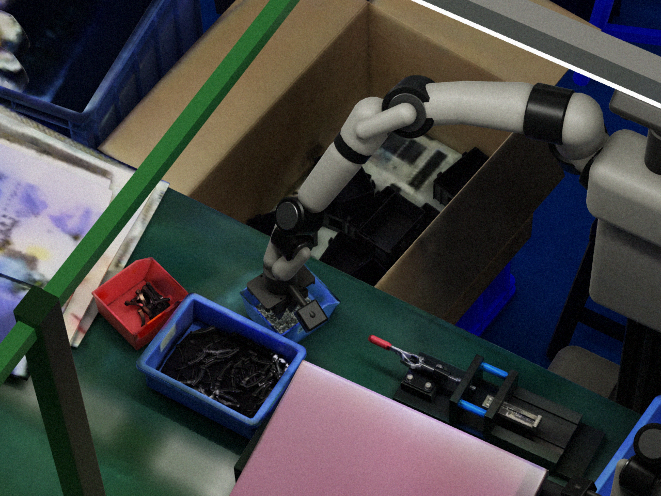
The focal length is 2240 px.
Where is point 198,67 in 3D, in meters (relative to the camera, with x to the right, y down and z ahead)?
(-0.256, -0.351, 4.360)

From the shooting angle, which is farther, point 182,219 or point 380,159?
point 380,159

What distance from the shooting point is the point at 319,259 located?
14.527ft

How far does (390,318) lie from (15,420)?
2.201 ft

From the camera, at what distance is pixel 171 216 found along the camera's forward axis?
13.316 feet

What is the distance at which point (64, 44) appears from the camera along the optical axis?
172.89 inches

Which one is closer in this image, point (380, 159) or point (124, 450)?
point (124, 450)

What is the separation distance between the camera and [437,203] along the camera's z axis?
456.4 centimetres

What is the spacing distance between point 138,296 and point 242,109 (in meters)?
0.535

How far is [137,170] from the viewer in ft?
9.421

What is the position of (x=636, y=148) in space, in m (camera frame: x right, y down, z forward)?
(0.477, -0.156, 3.500)

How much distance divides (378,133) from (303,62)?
87.5 cm

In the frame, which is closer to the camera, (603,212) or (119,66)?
(603,212)

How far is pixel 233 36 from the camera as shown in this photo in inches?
173.32

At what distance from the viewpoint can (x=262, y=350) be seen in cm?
386.4

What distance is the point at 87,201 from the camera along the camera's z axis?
404.1 cm

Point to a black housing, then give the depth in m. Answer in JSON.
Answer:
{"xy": [406, 220], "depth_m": 4.471}

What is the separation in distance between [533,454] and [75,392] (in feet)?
3.469
